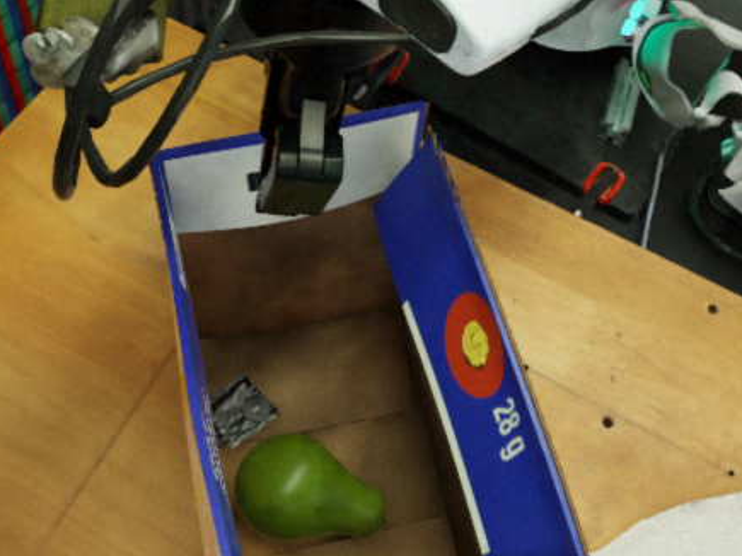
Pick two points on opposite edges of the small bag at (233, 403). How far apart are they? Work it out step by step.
True span ≈ 4.0 cm
Opposite edges: (221, 387), (254, 432)
Span in pixels = √((254 - 221)² + (432 - 387)²) = 56 px
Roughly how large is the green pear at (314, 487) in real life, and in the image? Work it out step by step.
True span ≈ 9.0 cm
Opposite edges: (234, 487), (373, 487)
Span in pixels = 373 - 234 = 139 px
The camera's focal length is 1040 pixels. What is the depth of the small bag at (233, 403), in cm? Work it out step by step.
Distance from the camera = focal length × true span / span in pixels = 1040 × 4.0 / 56 = 74.3 cm
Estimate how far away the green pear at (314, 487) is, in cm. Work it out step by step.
Distance from the camera = focal length × true span / span in pixels = 1040 × 9.0 / 139 = 67.3 cm
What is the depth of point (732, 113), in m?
1.04
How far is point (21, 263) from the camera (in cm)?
76.7
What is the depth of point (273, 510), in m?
0.63
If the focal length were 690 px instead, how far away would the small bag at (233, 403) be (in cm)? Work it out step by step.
Distance from the camera = focal length × true span / span in pixels = 690 × 4.0 / 56 = 49.3 cm
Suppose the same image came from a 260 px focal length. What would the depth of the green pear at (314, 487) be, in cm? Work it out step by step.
Distance from the camera = focal length × true span / span in pixels = 260 × 9.0 / 139 = 16.8 cm
